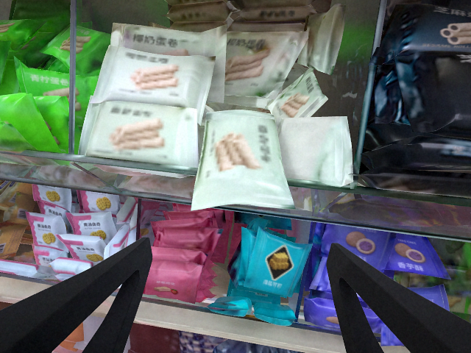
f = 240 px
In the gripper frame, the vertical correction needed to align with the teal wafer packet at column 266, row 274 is 13 cm down.
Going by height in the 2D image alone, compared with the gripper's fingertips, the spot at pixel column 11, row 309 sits lower.
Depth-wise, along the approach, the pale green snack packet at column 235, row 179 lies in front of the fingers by 4 cm.
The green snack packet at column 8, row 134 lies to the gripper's left.
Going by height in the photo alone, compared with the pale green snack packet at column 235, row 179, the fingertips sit lower.
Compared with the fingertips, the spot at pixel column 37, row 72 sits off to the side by 18 cm left.
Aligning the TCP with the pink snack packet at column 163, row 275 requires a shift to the left.
